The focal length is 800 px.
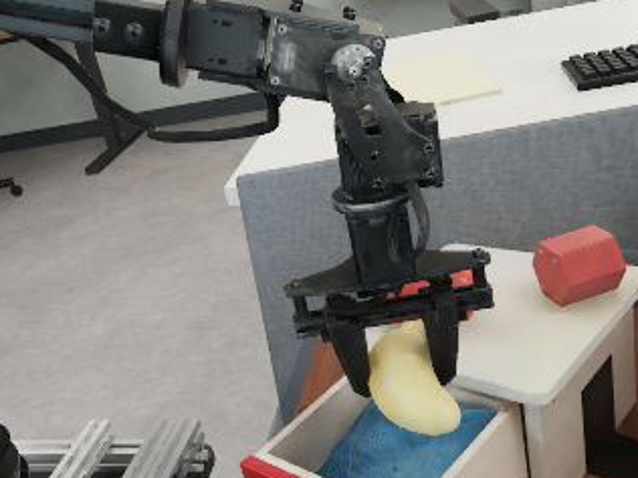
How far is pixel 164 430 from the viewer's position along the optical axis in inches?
24.66

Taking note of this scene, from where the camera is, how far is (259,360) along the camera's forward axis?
2.003 meters

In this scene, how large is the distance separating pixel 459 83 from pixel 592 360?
771mm

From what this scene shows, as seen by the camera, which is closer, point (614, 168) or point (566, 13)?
point (614, 168)

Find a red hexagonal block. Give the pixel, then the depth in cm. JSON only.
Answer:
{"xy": [598, 261], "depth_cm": 49.6}

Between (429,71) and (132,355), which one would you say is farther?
(132,355)

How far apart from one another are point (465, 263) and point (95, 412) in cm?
170.4

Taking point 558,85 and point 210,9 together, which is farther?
point 558,85

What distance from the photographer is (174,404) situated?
189.2 cm

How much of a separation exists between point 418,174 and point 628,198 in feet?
1.379

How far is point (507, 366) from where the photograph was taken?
0.465 metres

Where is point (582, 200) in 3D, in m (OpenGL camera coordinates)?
(0.229, 0.033, -0.717)

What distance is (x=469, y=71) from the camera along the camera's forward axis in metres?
1.258

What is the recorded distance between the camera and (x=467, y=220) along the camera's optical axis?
732 mm

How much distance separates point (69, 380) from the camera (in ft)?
6.861

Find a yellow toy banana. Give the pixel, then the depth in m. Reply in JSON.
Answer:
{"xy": [418, 404], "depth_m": 0.377}

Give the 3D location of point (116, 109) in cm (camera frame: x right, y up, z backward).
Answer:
(-9.8, 6.3, -38.6)

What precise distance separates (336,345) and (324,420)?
116 mm

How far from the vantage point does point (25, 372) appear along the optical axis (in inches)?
85.76
